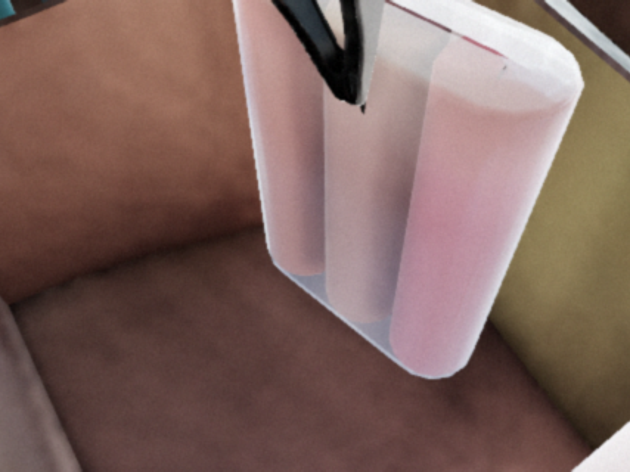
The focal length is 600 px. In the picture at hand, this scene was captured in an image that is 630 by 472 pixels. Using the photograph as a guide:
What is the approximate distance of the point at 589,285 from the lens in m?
0.282

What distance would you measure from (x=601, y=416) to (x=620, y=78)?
0.196m

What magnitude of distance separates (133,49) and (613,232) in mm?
228

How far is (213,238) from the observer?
0.443 meters

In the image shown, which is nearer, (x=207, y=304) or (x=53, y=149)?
(x=53, y=149)

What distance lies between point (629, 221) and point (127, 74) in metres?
0.234

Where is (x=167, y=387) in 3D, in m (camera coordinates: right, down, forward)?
(-0.092, 0.094, 0.374)

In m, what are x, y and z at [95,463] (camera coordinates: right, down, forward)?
(-0.127, 0.132, 0.346)

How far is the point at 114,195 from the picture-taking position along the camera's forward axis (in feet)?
1.202

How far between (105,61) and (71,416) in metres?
0.215

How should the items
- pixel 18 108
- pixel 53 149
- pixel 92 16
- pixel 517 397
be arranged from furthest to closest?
pixel 517 397 → pixel 53 149 → pixel 18 108 → pixel 92 16

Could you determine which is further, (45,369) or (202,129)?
(45,369)

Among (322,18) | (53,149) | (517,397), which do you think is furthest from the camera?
(517,397)

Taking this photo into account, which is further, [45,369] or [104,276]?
[104,276]

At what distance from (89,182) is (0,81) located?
10.0 centimetres

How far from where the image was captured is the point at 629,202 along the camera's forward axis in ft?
0.778

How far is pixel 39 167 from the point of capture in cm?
31.3

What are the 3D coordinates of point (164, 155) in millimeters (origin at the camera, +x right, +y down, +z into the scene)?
(-90, -48, 357)

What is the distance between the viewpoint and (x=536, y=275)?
320mm

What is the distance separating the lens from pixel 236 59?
1.053 feet

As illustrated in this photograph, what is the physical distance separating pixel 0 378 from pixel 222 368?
5.56 inches

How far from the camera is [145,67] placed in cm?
29.1

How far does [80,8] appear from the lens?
24.2cm
